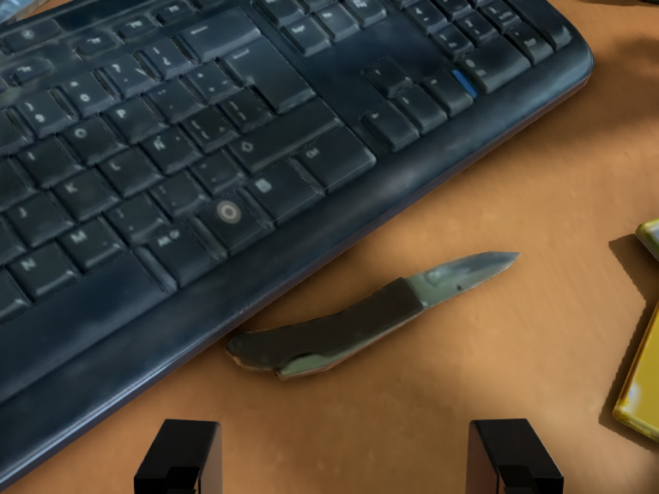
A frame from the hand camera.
(1) Tell me: point column 529, row 431 or the folding knife located at column 306, row 340, which is nearer the camera?
Solution: Point column 529, row 431
(2) Point column 552, row 477 vs point column 387, row 328: is the first one nearer the camera? True or false?
Solution: True
(3) Measure the folding knife located at column 306, row 340 to point column 378, row 53, straight line. Roughly is fine.
Solution: 0.15 meters
(4) What's the straight distance from point column 387, row 328 over to point column 552, row 477? Roughly is fine.
Solution: 0.19 meters
(5) Give me the depth of point column 232, row 298. Roughly is fine.
Solution: 0.28 meters
(6) Between point column 529, row 431 and point column 309, row 83, how far is it? Roughly is fine.
Solution: 0.25 meters
(7) the depth at point column 378, row 53? Roughly is fine.
Solution: 0.35 meters
